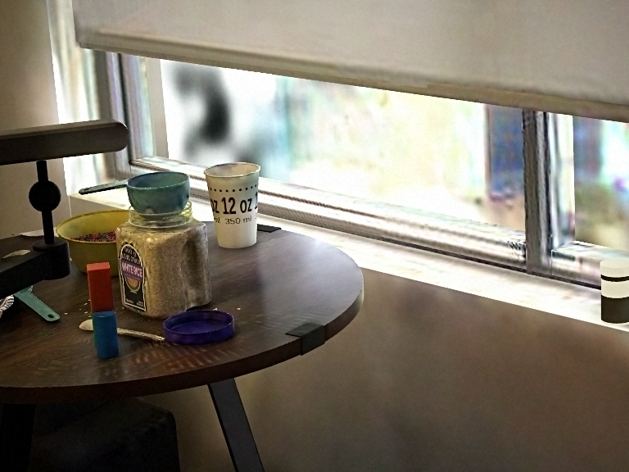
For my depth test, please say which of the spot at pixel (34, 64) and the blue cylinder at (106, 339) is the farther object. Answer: the spot at pixel (34, 64)
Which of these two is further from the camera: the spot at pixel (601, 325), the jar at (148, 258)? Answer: the spot at pixel (601, 325)
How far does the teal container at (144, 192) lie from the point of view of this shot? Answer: 2.39 m
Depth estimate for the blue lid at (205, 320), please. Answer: 2.40 m
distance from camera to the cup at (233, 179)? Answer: 2.70 m
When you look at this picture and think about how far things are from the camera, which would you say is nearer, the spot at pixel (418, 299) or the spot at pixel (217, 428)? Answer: the spot at pixel (418, 299)
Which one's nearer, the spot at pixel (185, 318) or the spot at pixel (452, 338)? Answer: the spot at pixel (185, 318)
